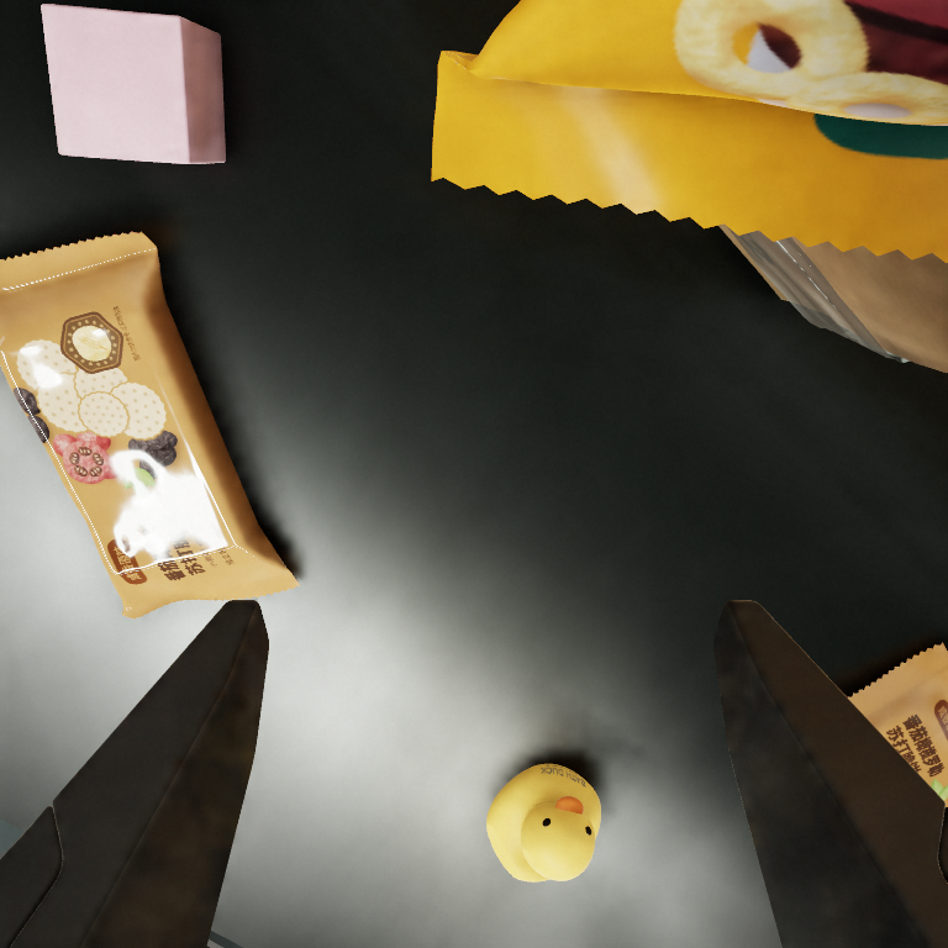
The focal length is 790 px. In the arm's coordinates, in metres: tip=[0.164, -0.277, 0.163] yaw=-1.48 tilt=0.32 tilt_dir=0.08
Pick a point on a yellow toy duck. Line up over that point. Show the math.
Yellow toy duck: pixel (548, 822)
Spot straight below the gripper: (479, 351)
Offset right in the picture ≈ 0.026 m
Offset up in the picture ≈ -0.173 m
Picture right, in the arm's axes = (cos(yaw), sin(yaw)) = (cos(-1.48), sin(-1.48)) = (0.091, -0.996)
Picture up, in the arm's axes = (-sin(yaw), cos(yaw)) = (0.996, 0.091)
Move = offset right × picture right + offset up × picture up = 0.026 × (0.091, -0.996) + (-0.173) × (0.996, 0.091) = (-0.170, -0.042) m
Goal = tip + move = (0.164, -0.277) + (-0.170, -0.042) = (-0.006, -0.319) m
Distance to move = √((-0.170)² + (-0.042)²) = 0.175 m
Lined up before moving (within 0.02 m)? 0.175 ≥ 0.02, so no
